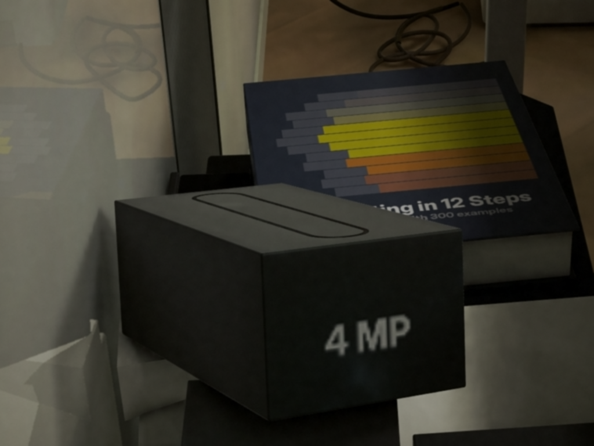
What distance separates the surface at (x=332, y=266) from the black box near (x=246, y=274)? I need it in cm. Close to 3.8 cm.
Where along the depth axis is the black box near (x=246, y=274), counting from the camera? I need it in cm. That's 67.4 cm.
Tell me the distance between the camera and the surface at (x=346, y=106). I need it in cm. Roughly 113.4 cm.
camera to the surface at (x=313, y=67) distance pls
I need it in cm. 231.4 cm from the camera.
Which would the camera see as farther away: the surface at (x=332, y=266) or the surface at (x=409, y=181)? I'd go with the surface at (x=409, y=181).
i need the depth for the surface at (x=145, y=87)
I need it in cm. Maybe 103.4 cm.
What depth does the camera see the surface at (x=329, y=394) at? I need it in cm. It's roughly 68.1 cm from the lens.
